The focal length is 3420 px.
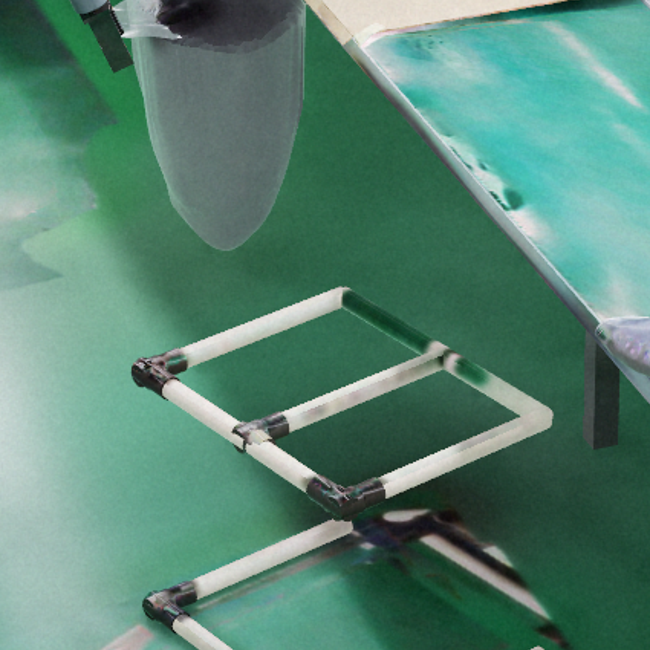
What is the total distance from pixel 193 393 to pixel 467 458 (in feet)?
1.266

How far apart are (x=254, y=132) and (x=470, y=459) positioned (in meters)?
1.163

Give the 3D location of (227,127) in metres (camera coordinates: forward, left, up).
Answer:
(5.385, 0.154, 0.311)

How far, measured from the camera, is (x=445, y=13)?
4.649 metres

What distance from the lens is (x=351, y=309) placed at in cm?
473.0

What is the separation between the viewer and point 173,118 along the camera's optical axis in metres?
5.428

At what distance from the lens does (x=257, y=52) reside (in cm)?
531.9

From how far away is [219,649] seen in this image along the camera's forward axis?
15.241ft

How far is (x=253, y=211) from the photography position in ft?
18.172

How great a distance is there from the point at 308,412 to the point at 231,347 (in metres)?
0.223

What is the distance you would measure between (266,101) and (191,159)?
16.3 centimetres

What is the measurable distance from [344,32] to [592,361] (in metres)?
0.741

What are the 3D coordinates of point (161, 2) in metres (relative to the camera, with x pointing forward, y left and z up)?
(5.408, 0.259, 0.511)

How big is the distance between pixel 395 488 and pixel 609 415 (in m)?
0.879

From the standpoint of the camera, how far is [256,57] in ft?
17.461

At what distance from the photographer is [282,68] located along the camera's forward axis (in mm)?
5388

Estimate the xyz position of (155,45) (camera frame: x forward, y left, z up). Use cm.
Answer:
(538.2, 26.8, 44.1)

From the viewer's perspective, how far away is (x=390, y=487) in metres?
4.305
